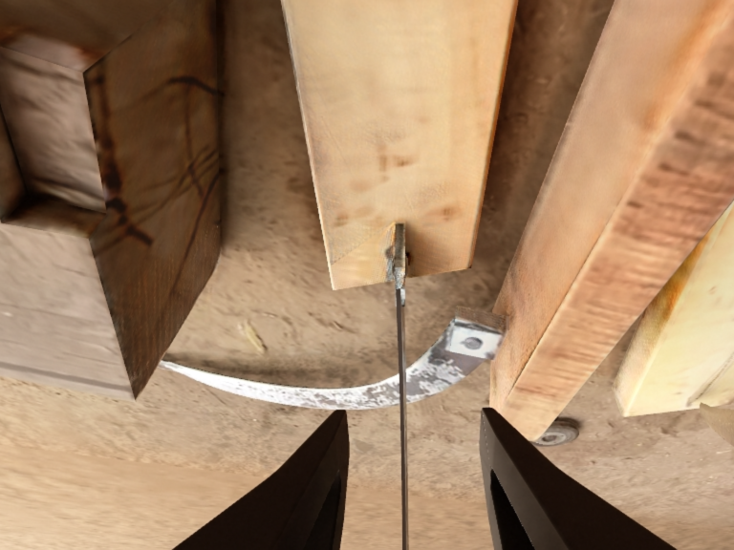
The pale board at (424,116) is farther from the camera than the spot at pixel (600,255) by 1.6 inches.
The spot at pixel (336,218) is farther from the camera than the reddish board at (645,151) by 4.1 inches.
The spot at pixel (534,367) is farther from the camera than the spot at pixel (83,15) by 2.5 inches.
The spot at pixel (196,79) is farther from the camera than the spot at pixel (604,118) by 1.0 inches.
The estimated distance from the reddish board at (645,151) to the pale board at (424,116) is 3.4 inches.
